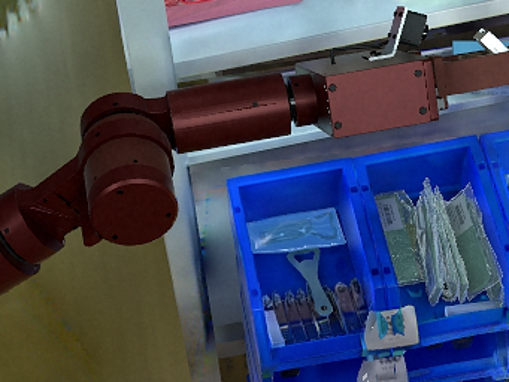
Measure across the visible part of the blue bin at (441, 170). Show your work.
Physical span ≈ 18.7 cm
Opposite edges: (422, 144), (461, 337)
Span in pixels = √((461 − 422)² + (337 − 144)²) = 197 px
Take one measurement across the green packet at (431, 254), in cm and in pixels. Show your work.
Physical span ≈ 10.8 cm
Opposite edges: (421, 191), (438, 297)
Span in pixels = √((438 − 421)² + (297 − 191)²) = 107 px
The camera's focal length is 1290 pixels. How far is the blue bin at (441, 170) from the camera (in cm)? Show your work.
Depth = focal length × physical span / span in pixels = 1290 × 18.7 / 197 = 122.5 cm
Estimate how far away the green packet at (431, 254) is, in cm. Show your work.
Depth = focal length × physical span / span in pixels = 1290 × 10.8 / 107 = 130.2 cm
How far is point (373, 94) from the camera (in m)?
0.869
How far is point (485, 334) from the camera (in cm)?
130.4
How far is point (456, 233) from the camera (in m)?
1.248
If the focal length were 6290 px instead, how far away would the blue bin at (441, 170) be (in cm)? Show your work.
Depth = focal length × physical span / span in pixels = 6290 × 18.7 / 197 = 597.1 cm
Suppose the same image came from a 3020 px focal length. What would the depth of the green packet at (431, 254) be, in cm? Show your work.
Depth = focal length × physical span / span in pixels = 3020 × 10.8 / 107 = 304.8 cm
